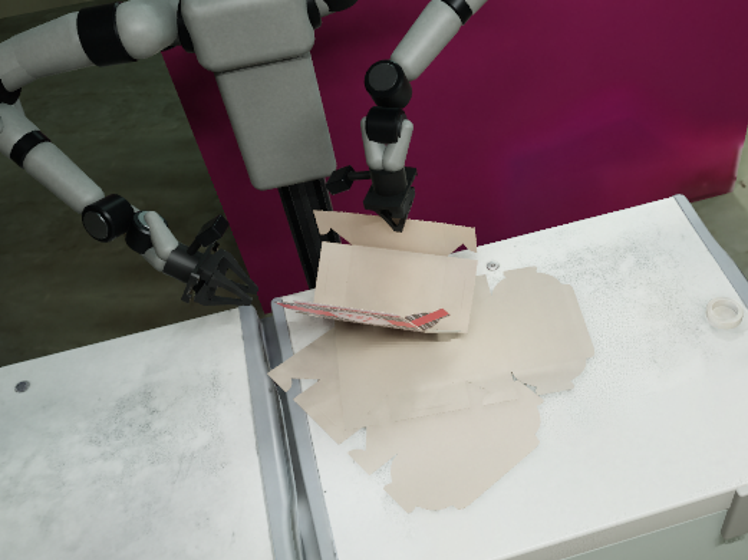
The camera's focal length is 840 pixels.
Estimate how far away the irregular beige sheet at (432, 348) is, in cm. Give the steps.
Actual size ≈ 43.6 cm
Opposite edges: (339, 366), (584, 321)
Apparent size = √((584 - 339)² + (366 - 321)²) = 249 px
Distance = focal length · actual size / apparent size = 840 · 43.6 / 249 = 147.1 cm
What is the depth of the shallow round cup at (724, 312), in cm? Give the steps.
Actual size ≈ 6.0 cm
Opposite edges: (706, 308), (742, 317)
Apparent size = √((742 - 706)² + (317 - 308)²) = 37 px
Distance = focal length · actual size / apparent size = 840 · 6.0 / 37 = 136.2 cm
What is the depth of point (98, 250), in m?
2.99
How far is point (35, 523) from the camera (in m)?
1.31
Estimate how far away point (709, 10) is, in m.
2.35
